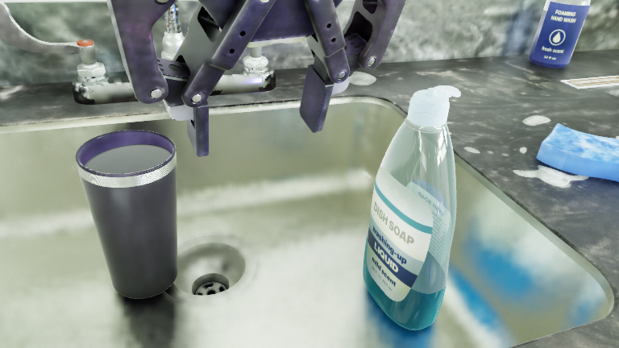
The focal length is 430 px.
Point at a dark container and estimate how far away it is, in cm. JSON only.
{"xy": [147, 240], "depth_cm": 41.2}
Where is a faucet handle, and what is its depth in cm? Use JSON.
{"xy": [86, 51], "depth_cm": 50.0}
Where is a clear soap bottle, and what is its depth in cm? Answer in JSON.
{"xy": [402, 231], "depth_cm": 38.1}
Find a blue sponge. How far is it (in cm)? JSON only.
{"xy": [587, 149], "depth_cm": 43.2}
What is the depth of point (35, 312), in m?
0.430
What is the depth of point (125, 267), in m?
0.425
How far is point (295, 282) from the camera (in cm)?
48.6
